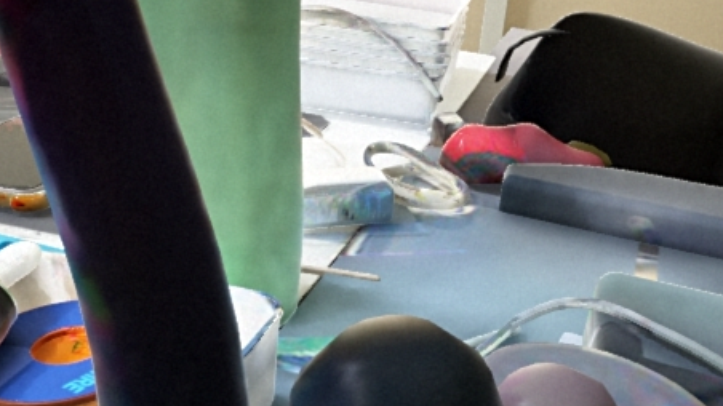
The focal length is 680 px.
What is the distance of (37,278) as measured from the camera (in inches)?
10.05

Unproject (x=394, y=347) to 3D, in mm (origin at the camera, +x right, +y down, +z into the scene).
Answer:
(2, 10, 45)

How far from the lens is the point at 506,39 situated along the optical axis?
1058 millimetres

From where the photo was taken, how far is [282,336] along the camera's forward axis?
0.904 ft

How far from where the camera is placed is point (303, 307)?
296mm

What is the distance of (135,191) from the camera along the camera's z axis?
67 millimetres

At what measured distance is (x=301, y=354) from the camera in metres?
0.265

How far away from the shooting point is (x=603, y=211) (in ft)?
1.256

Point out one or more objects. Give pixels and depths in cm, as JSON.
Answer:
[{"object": "white stacking tray", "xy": [442, 34], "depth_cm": 53.9}]

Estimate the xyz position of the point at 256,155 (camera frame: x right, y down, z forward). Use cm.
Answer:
(-3.4, -1.6, 24.8)

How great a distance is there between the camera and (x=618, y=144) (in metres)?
0.480
